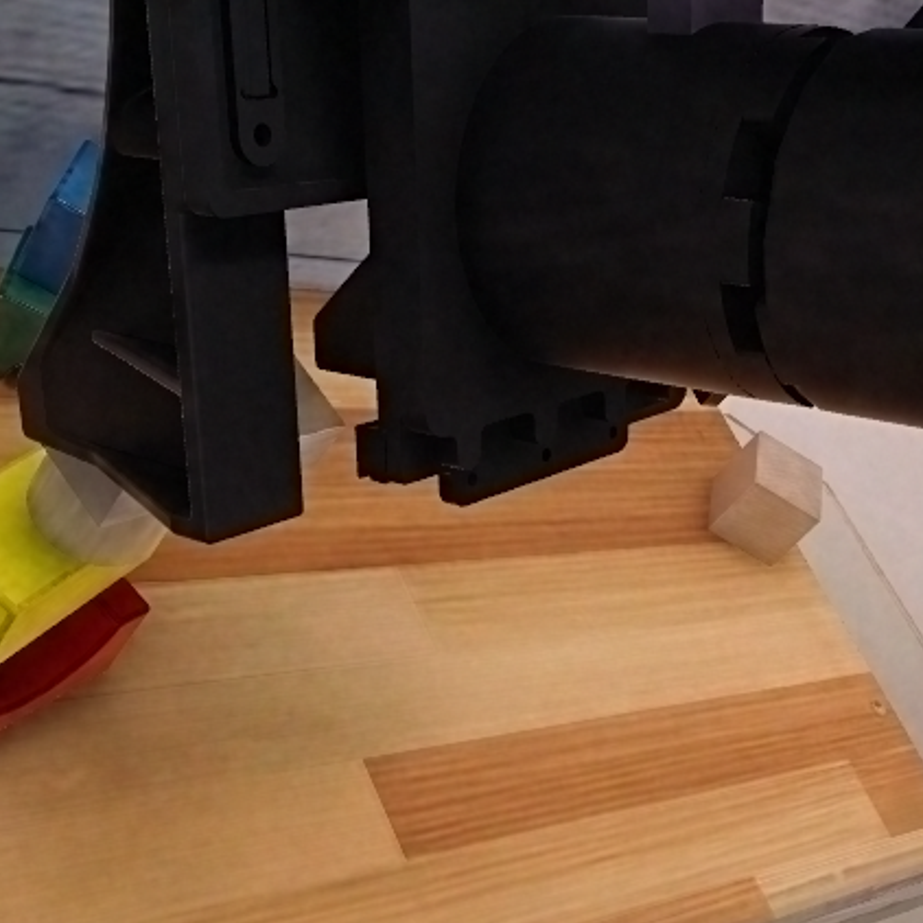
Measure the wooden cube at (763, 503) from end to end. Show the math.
Actual size: about 4.0 cm
Edge pixels: (737, 547), (795, 452)
Size in pixels = sqrt((795 - 737)^2 + (547 - 452)^2) = 111 px
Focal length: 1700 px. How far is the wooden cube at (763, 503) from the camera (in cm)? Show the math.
Depth = focal length * actual size / size in pixels = 1700 * 4.0 / 111 = 61.3 cm
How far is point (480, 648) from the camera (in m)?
0.50
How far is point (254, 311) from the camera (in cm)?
26.4
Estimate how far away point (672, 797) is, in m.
0.52
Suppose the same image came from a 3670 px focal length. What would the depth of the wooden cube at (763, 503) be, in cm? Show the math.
Depth = focal length * actual size / size in pixels = 3670 * 4.0 / 111 = 132.3 cm
